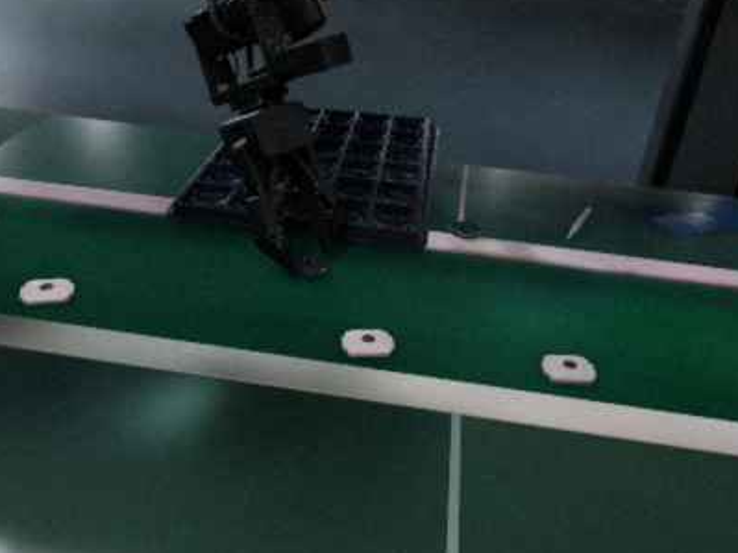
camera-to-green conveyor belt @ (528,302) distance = 821 millimeters
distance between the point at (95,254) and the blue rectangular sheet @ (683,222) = 759 millimeters
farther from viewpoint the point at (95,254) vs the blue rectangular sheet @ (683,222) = the blue rectangular sheet @ (683,222)
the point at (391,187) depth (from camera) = 1022 millimeters
